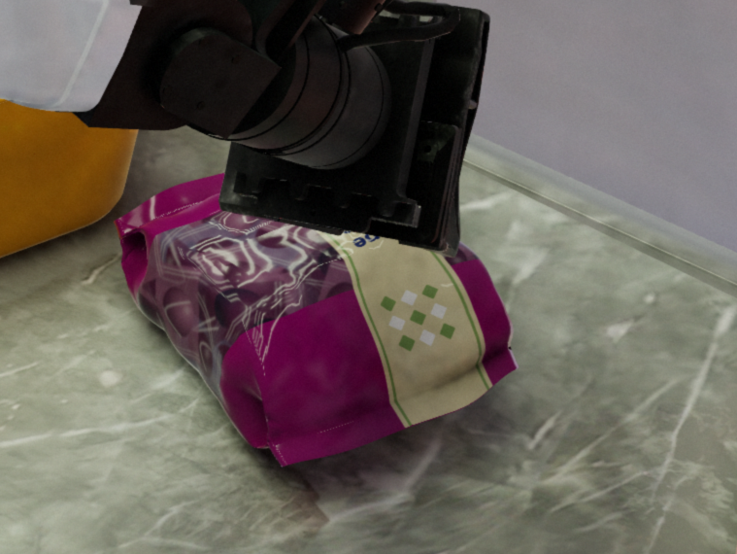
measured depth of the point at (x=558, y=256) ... 145 cm
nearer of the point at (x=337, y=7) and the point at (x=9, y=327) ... The point at (x=337, y=7)
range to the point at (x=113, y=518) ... 127 cm
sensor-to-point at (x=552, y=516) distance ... 131 cm
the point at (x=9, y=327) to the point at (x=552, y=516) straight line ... 27 cm
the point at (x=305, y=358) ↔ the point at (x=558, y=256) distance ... 21 cm
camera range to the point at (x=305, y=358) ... 129 cm
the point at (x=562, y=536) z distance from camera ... 130 cm
